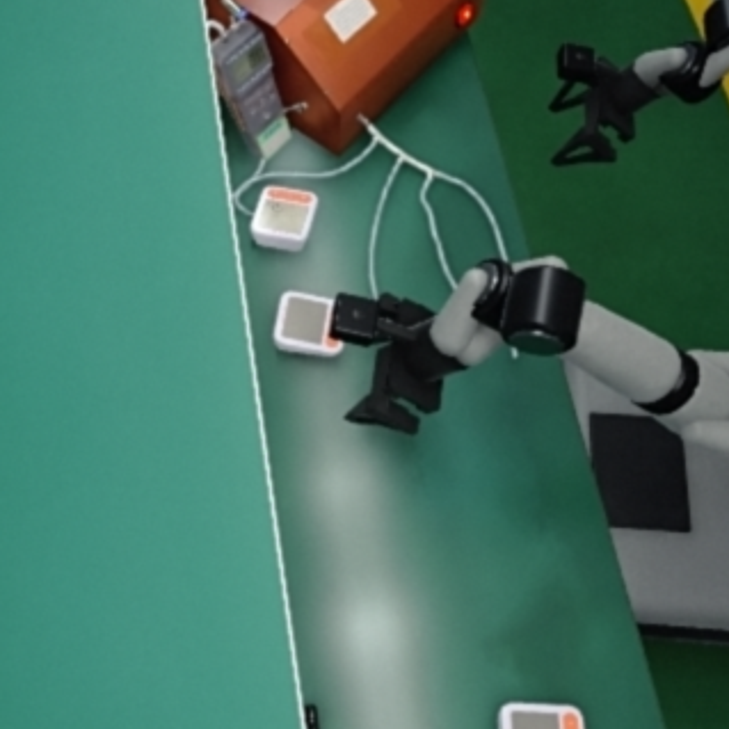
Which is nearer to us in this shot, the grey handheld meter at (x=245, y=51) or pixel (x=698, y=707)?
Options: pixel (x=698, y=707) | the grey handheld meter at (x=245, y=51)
the grey handheld meter at (x=245, y=51)
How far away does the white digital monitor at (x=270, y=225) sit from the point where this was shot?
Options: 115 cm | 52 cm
115 cm
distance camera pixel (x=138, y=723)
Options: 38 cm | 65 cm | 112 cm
38 cm
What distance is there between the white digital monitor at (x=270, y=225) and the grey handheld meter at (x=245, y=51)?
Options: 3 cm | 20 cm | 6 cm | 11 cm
20 cm
